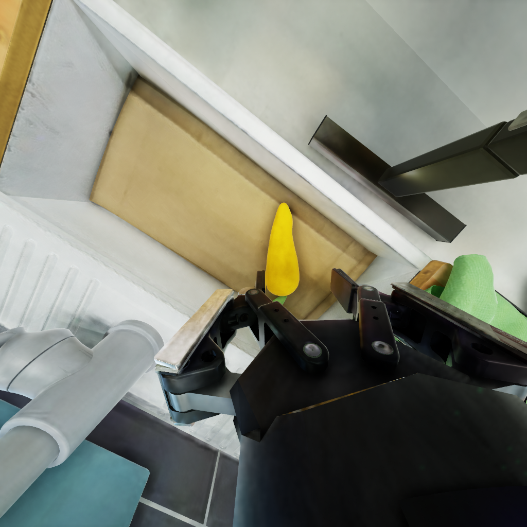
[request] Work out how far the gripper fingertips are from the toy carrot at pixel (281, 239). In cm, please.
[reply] 5.0 centimeters
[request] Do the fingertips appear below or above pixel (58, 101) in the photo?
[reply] Below
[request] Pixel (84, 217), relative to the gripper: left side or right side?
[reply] Left
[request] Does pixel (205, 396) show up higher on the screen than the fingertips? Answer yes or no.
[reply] No
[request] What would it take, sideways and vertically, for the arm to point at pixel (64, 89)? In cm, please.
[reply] Left by 19.0 centimeters; up by 15.0 centimeters
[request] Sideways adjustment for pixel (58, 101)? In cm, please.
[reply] Left by 19.6 centimeters
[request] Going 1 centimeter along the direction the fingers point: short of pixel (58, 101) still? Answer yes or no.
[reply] Yes
